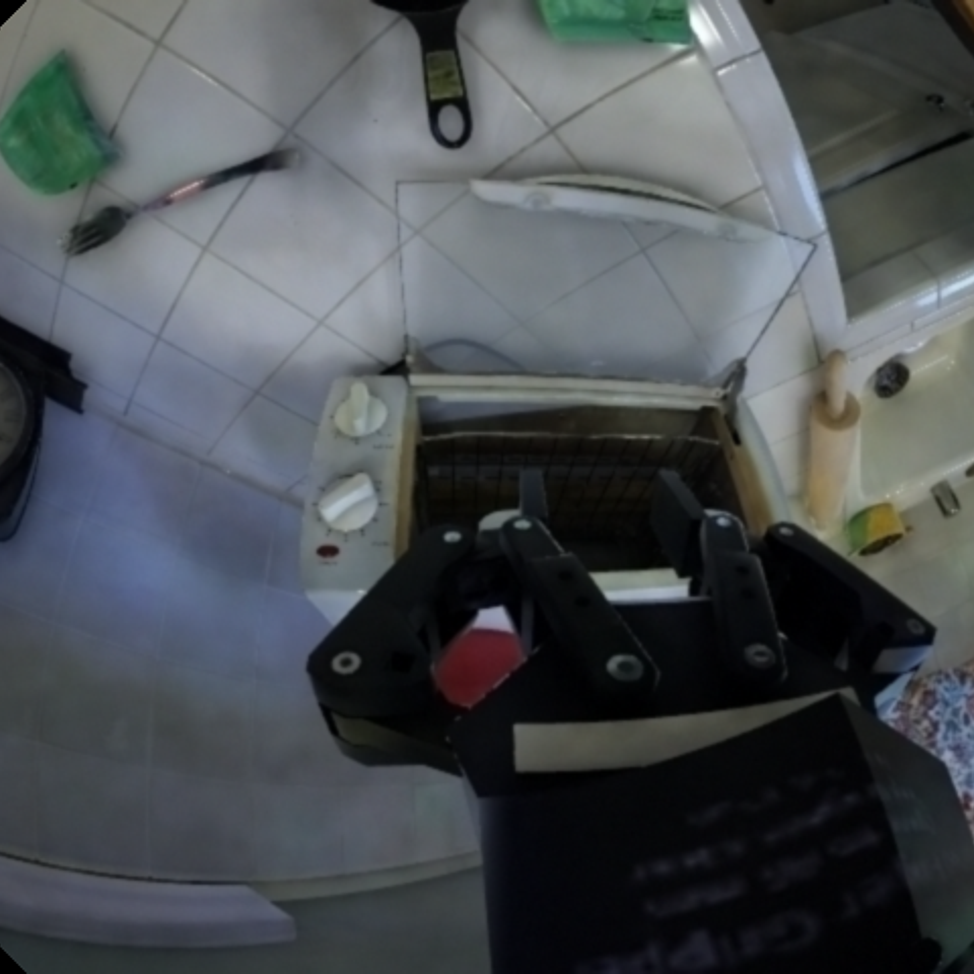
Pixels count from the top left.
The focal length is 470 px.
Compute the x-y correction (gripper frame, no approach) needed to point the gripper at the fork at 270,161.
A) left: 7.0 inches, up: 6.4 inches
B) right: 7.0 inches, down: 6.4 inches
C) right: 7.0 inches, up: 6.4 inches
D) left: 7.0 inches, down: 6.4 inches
A
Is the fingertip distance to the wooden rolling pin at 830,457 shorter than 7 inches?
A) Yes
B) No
B
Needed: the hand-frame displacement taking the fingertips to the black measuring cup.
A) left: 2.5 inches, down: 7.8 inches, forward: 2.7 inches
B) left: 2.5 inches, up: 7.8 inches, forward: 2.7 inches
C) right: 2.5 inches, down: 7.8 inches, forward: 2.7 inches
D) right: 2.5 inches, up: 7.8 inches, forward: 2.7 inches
B
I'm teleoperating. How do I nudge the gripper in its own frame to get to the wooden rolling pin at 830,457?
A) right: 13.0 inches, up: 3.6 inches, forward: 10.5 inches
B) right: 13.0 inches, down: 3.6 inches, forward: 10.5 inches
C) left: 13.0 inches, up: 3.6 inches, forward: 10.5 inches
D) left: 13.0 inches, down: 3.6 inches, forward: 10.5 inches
B
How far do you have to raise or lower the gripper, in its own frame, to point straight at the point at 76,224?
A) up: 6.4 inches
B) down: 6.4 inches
A
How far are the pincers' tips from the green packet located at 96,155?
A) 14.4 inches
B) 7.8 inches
A
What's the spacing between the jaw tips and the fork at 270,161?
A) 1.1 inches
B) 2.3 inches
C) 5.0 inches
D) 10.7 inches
D
